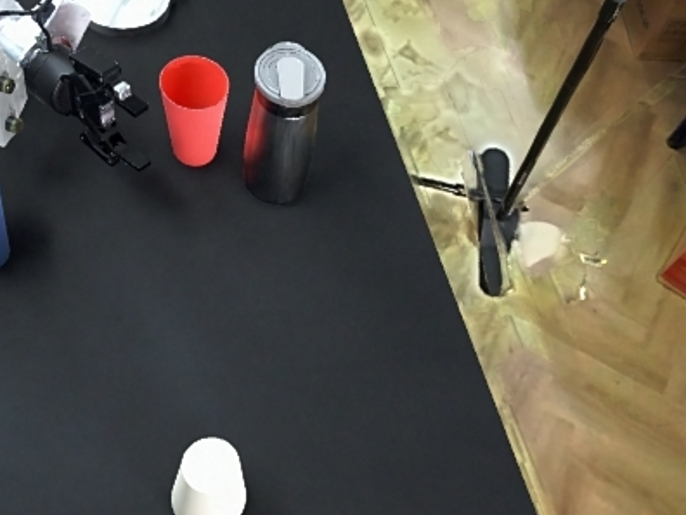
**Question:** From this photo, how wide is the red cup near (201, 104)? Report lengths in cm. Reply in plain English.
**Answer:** The width across the red cup near (201, 104) works out to 7.5 cm.

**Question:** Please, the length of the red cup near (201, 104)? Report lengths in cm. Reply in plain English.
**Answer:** Taking its longest dimension, the red cup near (201, 104) measures about 15.9 cm.

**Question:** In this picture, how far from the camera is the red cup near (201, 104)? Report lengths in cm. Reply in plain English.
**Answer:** Seen from the camera, the red cup near (201, 104) lies at a depth of 123.5 cm.

